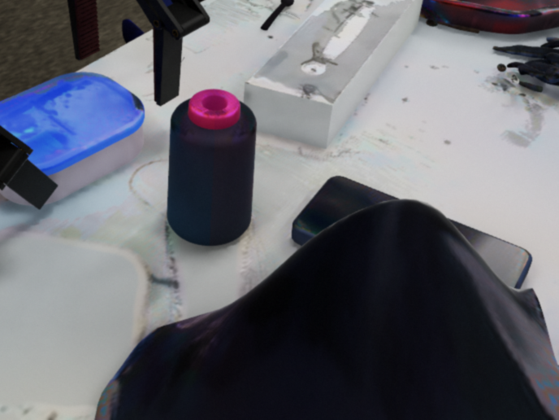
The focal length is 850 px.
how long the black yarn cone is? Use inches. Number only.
4.6

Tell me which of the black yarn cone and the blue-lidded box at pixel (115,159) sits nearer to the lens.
black yarn cone

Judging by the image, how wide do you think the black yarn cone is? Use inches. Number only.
2.4

